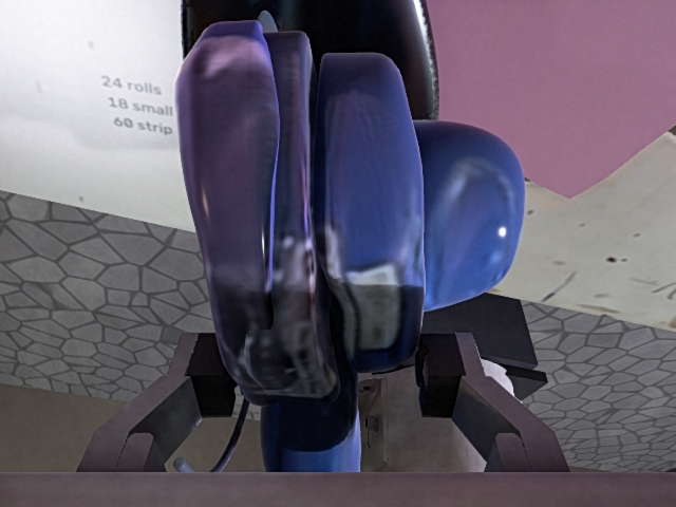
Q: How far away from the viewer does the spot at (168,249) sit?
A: 67.8 inches
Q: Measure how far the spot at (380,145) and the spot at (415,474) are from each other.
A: 2.7 inches
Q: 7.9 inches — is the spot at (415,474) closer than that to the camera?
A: yes
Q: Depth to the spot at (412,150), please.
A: 4.3 inches
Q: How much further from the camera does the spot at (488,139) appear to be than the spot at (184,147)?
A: 1.5 inches
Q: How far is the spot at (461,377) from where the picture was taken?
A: 4.9 inches
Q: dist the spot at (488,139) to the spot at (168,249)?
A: 67.4 inches
